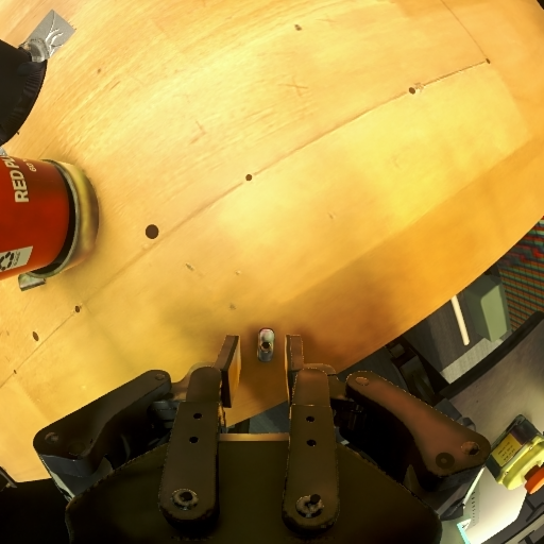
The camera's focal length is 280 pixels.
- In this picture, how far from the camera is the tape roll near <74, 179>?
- 13.5cm.
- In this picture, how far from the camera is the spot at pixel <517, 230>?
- 16.1cm.
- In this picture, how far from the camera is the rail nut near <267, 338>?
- 17.3cm.
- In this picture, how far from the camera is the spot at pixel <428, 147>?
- 15.0cm.
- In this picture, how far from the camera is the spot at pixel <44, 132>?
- 14.3cm.
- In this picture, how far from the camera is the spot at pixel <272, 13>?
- 12.9cm.
